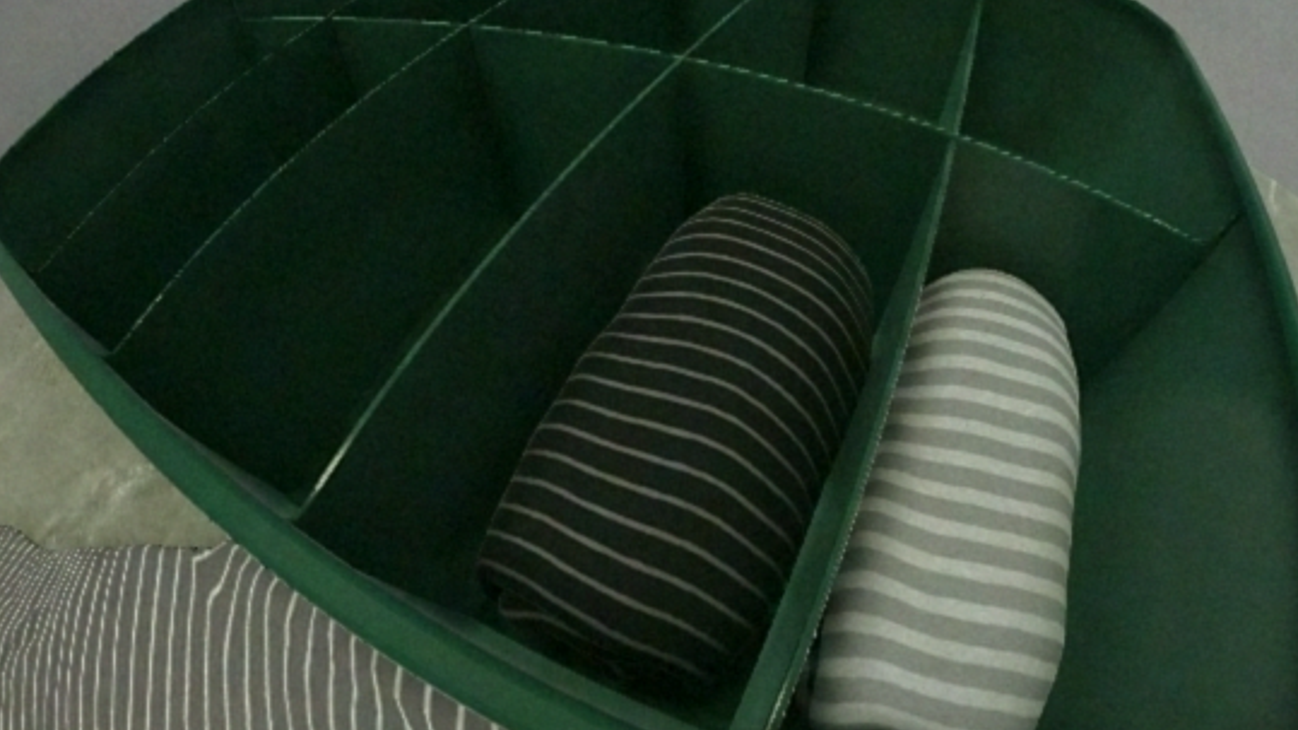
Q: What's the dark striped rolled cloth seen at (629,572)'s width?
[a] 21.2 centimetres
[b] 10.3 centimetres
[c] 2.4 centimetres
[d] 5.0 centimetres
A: [d]
